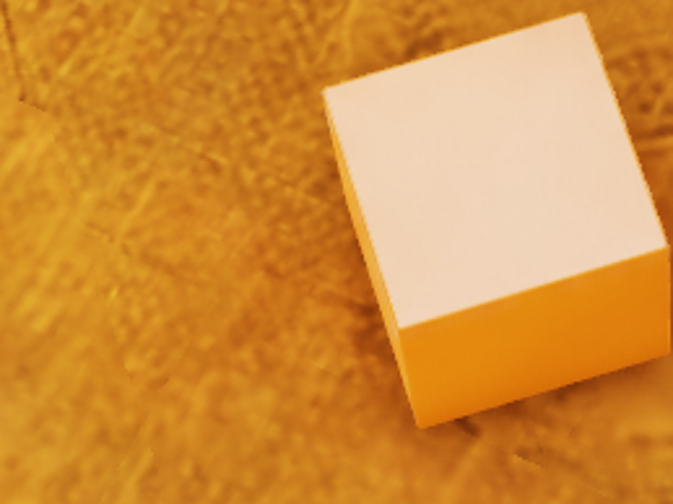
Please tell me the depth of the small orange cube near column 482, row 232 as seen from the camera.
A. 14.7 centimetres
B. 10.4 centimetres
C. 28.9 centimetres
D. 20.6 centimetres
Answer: C. 28.9 centimetres
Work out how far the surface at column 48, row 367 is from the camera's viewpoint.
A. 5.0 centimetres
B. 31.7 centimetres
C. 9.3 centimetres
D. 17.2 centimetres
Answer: B. 31.7 centimetres
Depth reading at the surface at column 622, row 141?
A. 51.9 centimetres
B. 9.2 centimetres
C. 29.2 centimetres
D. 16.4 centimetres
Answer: C. 29.2 centimetres
